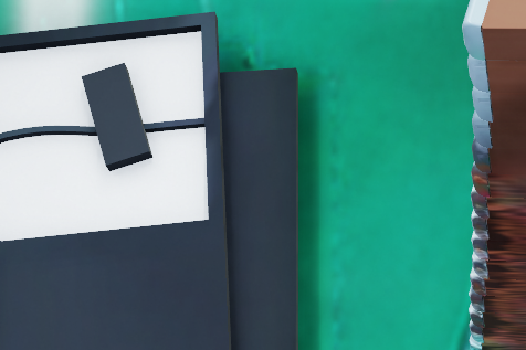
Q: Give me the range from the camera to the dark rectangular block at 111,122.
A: approximately 60.1 centimetres
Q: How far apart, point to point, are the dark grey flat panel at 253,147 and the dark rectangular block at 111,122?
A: approximately 4.8 centimetres
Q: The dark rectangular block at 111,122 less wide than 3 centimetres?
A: yep
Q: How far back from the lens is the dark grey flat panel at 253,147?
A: approximately 60.0 centimetres
